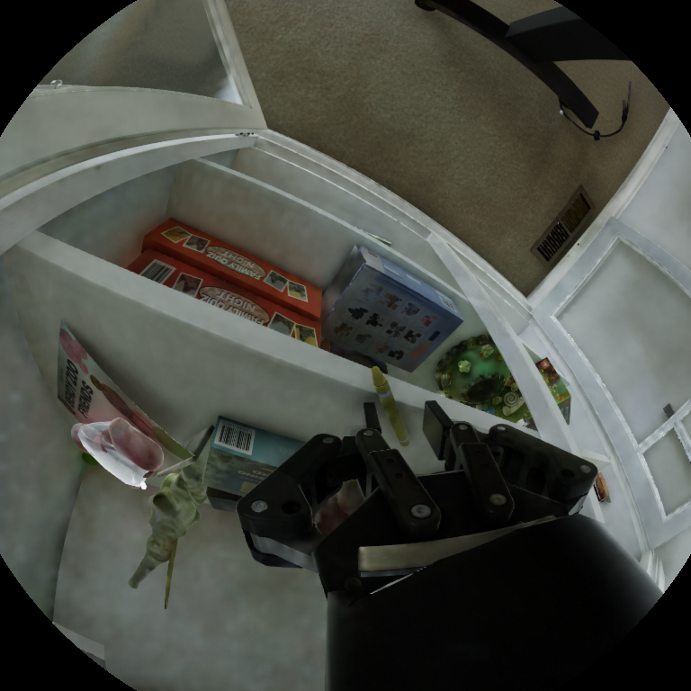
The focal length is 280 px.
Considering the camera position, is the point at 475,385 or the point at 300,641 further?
the point at 475,385

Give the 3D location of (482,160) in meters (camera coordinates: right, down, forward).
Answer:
(0.390, -0.525, 0.601)

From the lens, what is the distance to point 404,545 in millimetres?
57

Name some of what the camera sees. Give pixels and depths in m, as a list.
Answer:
- yellow crayon (386, 394): 0.153 m
- package (93, 406): 0.161 m
- red game boxes (250, 275): 0.356 m
- blue box (379, 321): 0.410 m

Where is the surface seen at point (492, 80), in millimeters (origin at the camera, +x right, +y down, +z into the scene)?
(396, -714, 427)

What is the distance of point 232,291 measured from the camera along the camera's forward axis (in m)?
0.332

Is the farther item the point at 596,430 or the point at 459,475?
the point at 596,430

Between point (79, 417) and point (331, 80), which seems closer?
point (79, 417)

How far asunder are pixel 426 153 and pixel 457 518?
0.803 m

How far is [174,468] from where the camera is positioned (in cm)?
17.6

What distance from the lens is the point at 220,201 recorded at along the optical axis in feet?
1.089

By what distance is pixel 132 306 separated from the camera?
0.114 m

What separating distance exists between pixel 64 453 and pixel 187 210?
387mm

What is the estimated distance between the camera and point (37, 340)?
4.91 inches

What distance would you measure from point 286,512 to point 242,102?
63.3 centimetres

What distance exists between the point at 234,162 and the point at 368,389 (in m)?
0.633

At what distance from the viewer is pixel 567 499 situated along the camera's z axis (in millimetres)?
68

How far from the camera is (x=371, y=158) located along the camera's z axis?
2.033 feet
